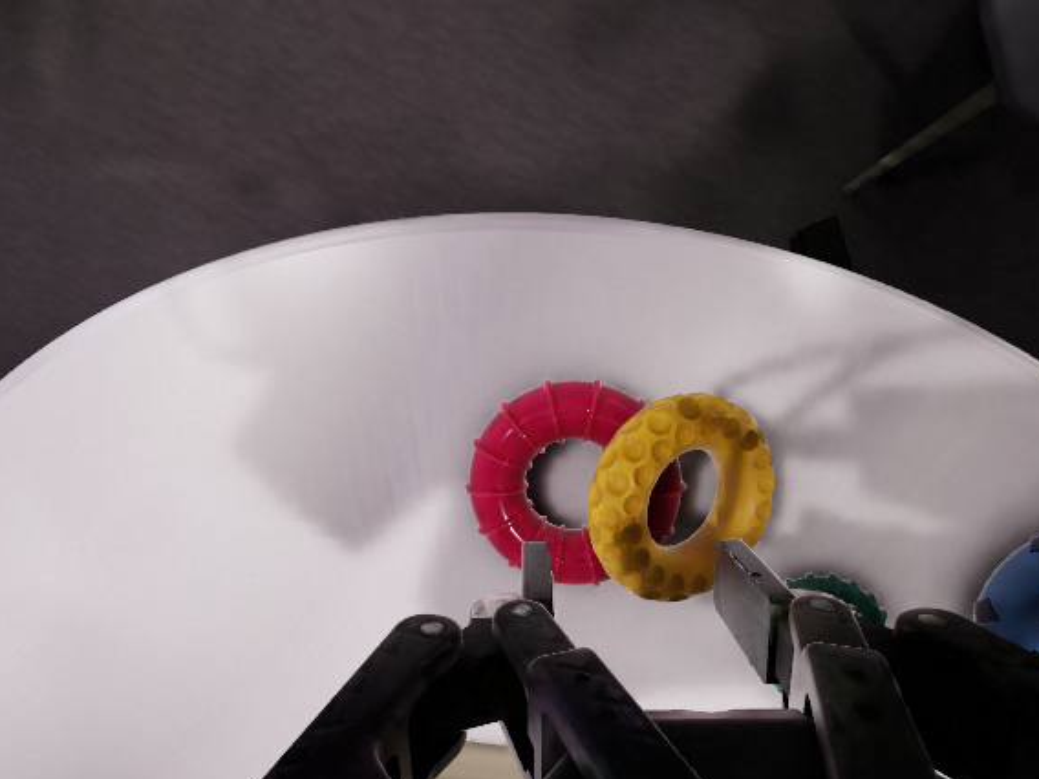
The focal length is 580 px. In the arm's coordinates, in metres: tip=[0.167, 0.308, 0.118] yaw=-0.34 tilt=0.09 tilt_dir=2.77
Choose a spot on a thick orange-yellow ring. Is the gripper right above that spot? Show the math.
Thick orange-yellow ring: pixel (672, 425)
Where the gripper would land: (615, 510)
Gap right in the image ≈ 0.021 m
Gap up in the image ≈ 0.030 m
Image right, in the arm's axes = (cos(yaw), sin(yaw)) = (cos(-0.34), sin(-0.34)) = (0.943, -0.333)
Image up, in the arm's axes = (-sin(yaw), cos(yaw)) = (0.333, 0.943)
Move = gap right × image right + gap up × image up = 0.021 × (0.943, -0.333) + 0.030 × (0.333, 0.943) = (0.030, 0.021) m
Goal = tip + move = (0.167, 0.308) + (0.030, 0.021) = (0.197, 0.329) m
Length of the move = √(0.030² + 0.021²) = 0.037 m
Lined up (within 0.02 m)? 0.037 ≥ 0.02, so no
